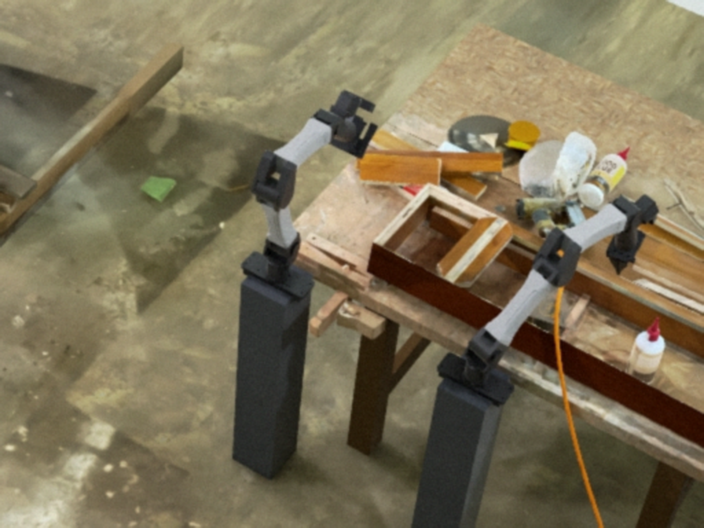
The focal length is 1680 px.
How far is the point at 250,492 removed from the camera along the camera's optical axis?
5011 millimetres

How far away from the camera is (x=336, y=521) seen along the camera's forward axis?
16.296ft

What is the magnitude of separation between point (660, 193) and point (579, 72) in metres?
0.55

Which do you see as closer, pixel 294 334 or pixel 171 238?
pixel 294 334

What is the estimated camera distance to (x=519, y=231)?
4.56 m

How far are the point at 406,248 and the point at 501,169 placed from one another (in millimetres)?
391

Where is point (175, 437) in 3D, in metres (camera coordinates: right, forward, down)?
(-0.537, 5.125, 0.529)

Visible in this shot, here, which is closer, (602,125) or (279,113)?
(602,125)

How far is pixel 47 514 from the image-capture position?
490.0 cm

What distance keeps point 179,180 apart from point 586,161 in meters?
1.69

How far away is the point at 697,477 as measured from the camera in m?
4.23

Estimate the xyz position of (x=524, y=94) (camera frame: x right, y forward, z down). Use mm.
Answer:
(525, 5131, -517)

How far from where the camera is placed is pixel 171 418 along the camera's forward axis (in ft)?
16.97

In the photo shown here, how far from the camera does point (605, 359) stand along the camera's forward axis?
4430 millimetres

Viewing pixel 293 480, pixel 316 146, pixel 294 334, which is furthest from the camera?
pixel 293 480

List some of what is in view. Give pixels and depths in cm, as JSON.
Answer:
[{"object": "yellow tub", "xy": [527, 135], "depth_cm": 491.6}, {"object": "brown cross divider", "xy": [475, 241], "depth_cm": 451.1}, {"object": "olive green nail gun", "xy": [543, 216], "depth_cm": 463.7}, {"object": "white plastic bag", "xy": [574, 175], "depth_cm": 475.0}, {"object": "glue bottle", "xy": [611, 162], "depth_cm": 483.8}]

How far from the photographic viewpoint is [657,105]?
16.884ft

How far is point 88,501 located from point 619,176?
181.2cm
